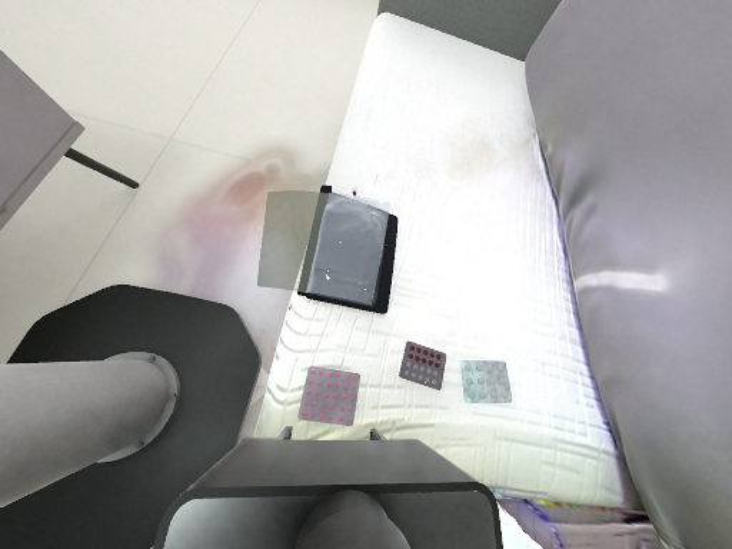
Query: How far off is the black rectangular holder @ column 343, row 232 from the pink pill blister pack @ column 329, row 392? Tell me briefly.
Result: Roughly 211 millimetres in a straight line.
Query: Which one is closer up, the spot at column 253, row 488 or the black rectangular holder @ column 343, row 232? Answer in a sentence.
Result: The spot at column 253, row 488 is closest.
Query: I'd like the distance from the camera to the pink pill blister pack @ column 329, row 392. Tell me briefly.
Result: Estimated at 299 millimetres.
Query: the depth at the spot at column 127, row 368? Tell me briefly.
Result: 460 millimetres or so.
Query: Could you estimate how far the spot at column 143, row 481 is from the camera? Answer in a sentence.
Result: That's 482 millimetres.
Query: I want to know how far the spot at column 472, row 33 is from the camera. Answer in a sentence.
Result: The depth is 629 millimetres.
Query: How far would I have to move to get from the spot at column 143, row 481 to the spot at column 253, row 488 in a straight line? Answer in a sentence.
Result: It comes to 658 millimetres.
